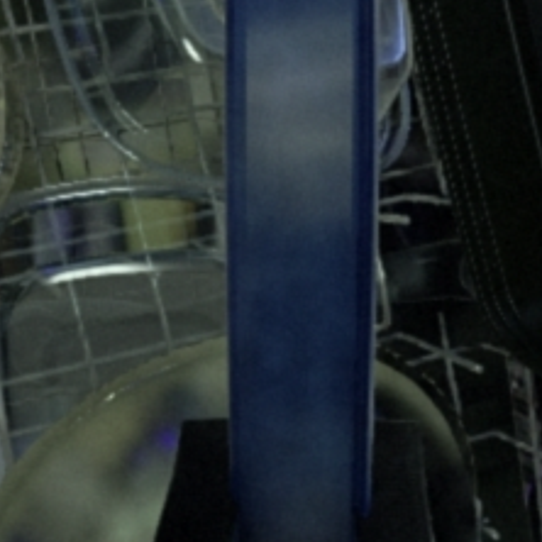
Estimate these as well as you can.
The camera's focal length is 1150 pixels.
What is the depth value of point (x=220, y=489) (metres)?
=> Maybe 0.114 m.
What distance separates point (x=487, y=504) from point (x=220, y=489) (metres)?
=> About 0.970 m apart.
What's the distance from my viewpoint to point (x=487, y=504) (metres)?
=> The depth is 1.041 m.
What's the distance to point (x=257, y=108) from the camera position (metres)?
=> 0.102 m.
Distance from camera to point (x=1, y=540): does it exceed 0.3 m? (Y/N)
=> Y
